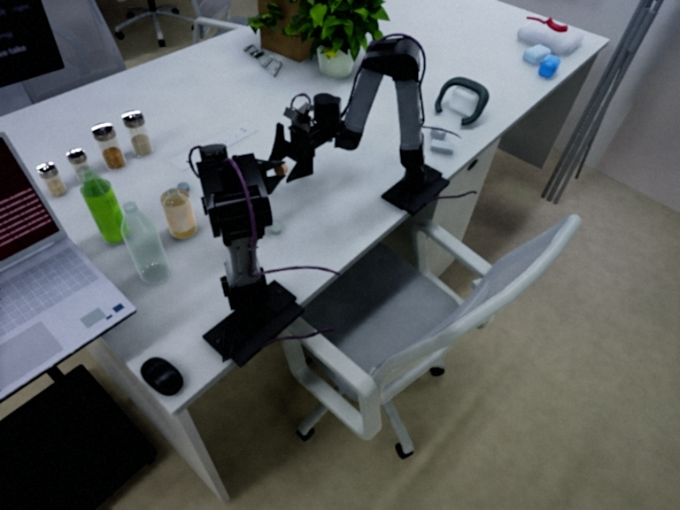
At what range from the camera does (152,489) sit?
4.774 ft

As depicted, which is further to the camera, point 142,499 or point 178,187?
point 142,499

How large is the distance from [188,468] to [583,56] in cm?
224.9

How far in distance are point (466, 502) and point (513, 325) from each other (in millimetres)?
756

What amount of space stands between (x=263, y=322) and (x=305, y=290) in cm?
13.4

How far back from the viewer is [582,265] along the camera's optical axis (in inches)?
86.44

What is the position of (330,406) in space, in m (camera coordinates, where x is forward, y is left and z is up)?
(1.246, 0.025, -0.413)

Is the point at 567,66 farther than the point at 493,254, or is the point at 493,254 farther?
the point at 493,254

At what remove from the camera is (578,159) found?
2.255m

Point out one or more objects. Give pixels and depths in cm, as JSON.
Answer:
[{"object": "neck band", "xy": [464, 96], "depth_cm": 156.7}, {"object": "potted plant", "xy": [333, 46], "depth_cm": 155.6}, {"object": "flat white strip", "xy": [248, 127], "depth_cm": 148.6}, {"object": "water bottle", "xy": [135, 235], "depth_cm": 93.9}, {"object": "glass seasoning jar", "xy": [110, 159], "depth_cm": 128.0}, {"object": "drink bottle", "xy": [171, 203], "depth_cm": 108.3}]

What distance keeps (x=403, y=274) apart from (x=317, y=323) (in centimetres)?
33.5

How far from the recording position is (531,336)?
1916 millimetres

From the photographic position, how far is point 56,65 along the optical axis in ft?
2.418

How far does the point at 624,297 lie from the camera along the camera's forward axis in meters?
2.082

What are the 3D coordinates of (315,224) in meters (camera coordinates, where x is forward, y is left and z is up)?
(1.218, 0.065, 0.081)

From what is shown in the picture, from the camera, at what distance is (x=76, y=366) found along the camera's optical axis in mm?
1711

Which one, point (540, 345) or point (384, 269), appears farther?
point (540, 345)

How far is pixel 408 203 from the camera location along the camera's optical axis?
1277 millimetres
